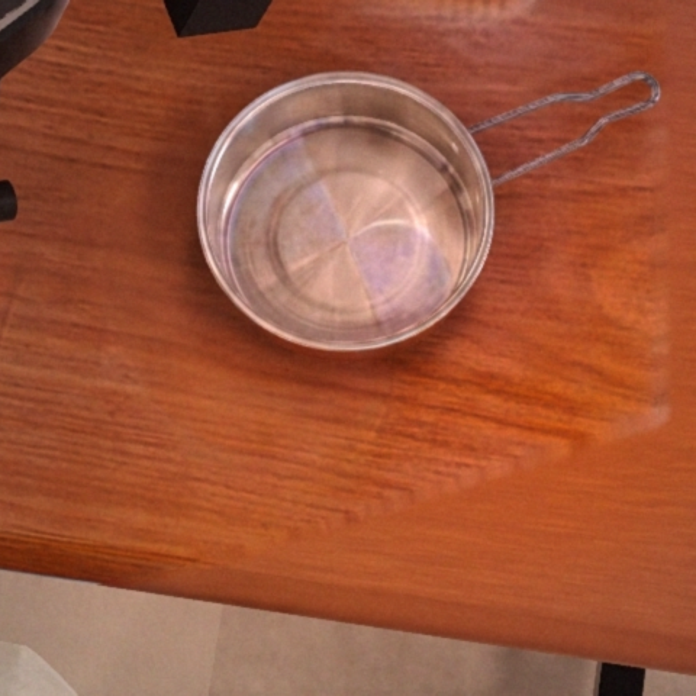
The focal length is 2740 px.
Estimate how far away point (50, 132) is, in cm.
95.0
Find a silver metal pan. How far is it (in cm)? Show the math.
Location: (392, 208)
Edge pixels: (322, 72), (491, 238)
Apparent size = √((491 − 322)² + (238 − 72)²) = 237 px
Physical size ≈ 8.2 cm
Depth = focal length × physical size / apparent size = 2740 × 8.2 / 237 = 94.8 cm
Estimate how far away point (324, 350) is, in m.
0.895
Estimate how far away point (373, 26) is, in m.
0.964
